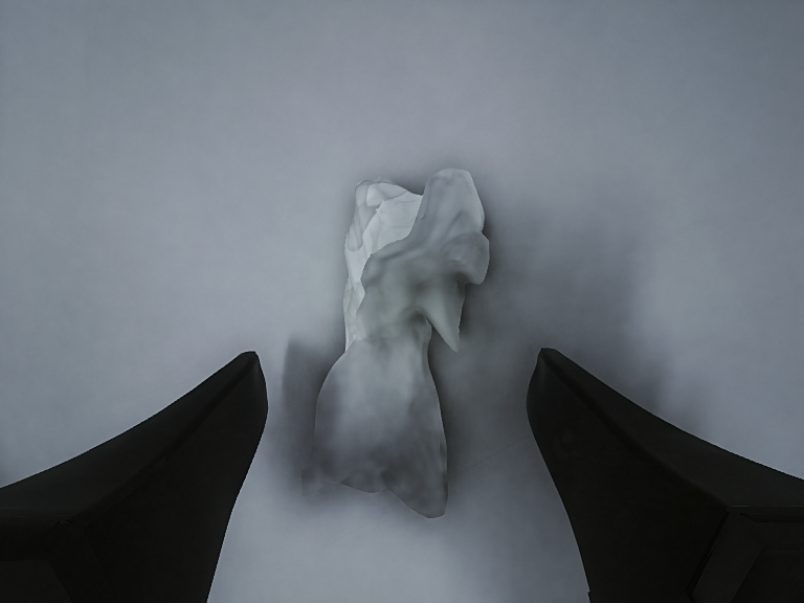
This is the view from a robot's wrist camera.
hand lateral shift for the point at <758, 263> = 0.124 m to the right.
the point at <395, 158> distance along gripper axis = 0.043 m.
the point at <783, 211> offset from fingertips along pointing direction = 0.037 m.
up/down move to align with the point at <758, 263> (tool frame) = 0.024 m up.
